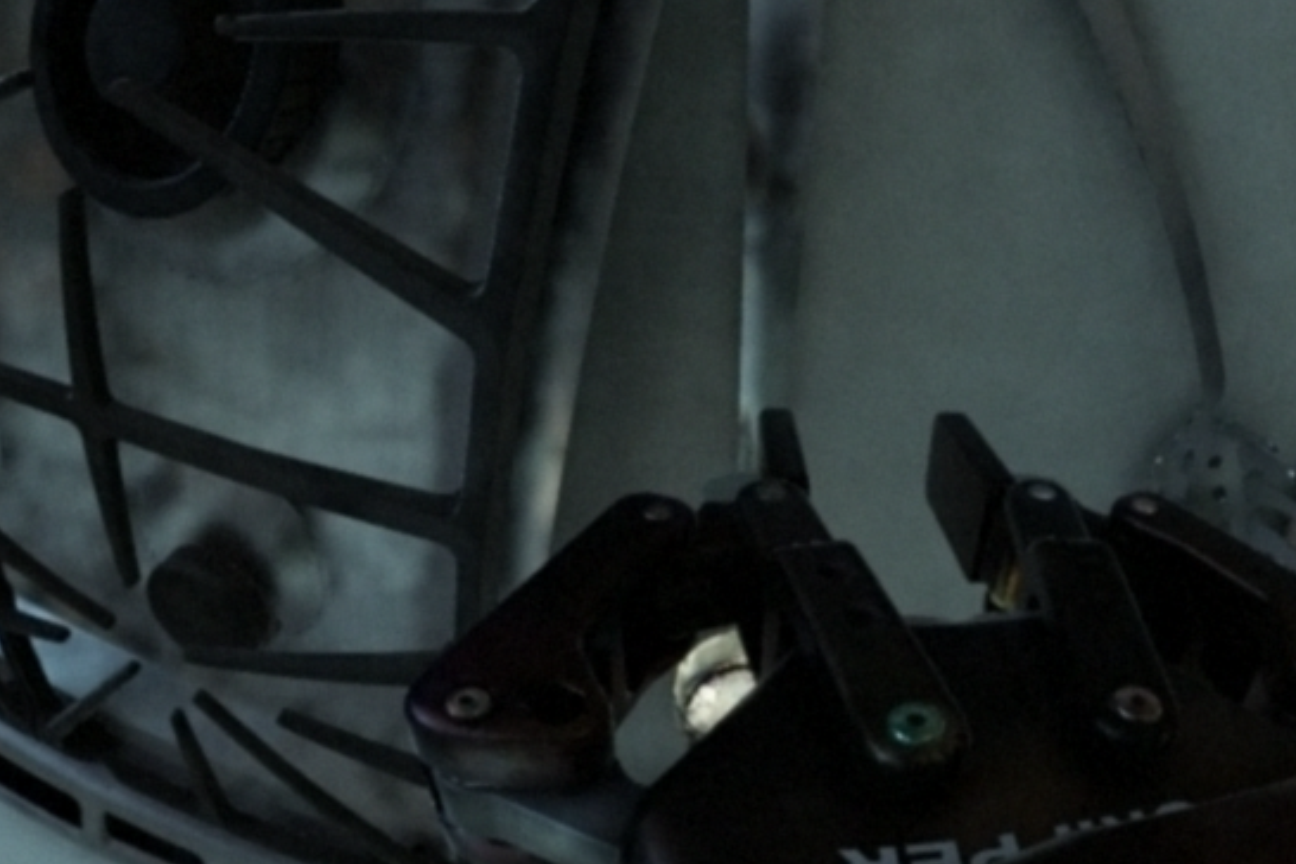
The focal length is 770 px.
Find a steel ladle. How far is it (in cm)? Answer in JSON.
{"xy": [774, 115], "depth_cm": 18.9}
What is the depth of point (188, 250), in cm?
22.6
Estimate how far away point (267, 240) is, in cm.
22.7
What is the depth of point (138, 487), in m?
0.29
